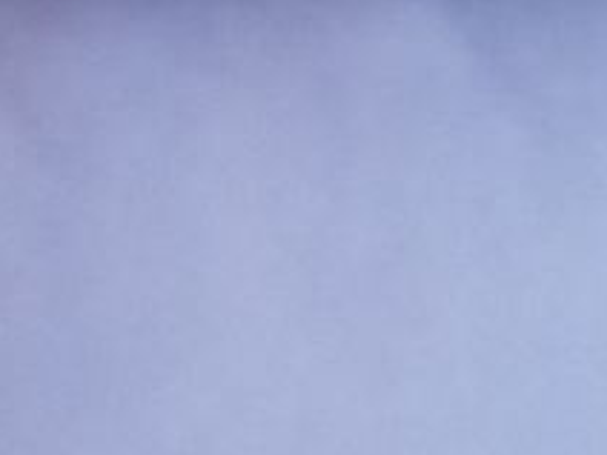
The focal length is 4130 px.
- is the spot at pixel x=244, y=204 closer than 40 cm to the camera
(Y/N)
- Y
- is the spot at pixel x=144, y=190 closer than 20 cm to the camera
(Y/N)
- N
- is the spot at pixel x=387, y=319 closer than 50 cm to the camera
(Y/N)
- Y
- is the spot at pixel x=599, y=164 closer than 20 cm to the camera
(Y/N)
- N
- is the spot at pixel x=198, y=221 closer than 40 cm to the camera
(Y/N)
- Y
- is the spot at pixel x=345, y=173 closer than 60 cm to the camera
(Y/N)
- Y
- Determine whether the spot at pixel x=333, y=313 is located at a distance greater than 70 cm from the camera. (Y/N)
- N
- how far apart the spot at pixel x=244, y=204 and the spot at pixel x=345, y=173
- 0.8 cm
